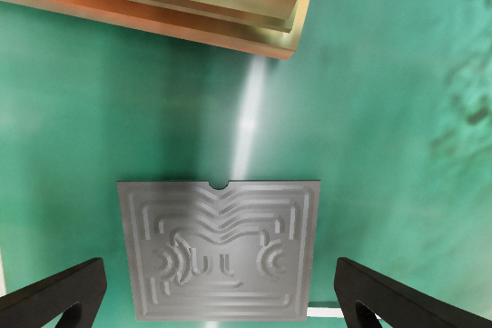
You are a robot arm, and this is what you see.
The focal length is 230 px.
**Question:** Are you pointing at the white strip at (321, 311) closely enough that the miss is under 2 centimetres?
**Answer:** No

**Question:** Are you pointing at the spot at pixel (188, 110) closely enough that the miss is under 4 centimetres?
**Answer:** No

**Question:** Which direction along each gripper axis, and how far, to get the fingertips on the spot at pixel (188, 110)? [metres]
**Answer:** left 0.012, up 0.059, forward 0.014

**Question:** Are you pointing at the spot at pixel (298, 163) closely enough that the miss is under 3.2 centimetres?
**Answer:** No

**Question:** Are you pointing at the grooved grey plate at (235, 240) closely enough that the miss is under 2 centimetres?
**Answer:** Yes

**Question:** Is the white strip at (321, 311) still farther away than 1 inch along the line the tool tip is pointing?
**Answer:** No

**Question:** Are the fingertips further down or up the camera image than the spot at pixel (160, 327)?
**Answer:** Up

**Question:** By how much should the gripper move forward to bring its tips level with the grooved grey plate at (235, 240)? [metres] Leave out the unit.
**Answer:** 0.011

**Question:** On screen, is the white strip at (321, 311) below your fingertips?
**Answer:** Yes

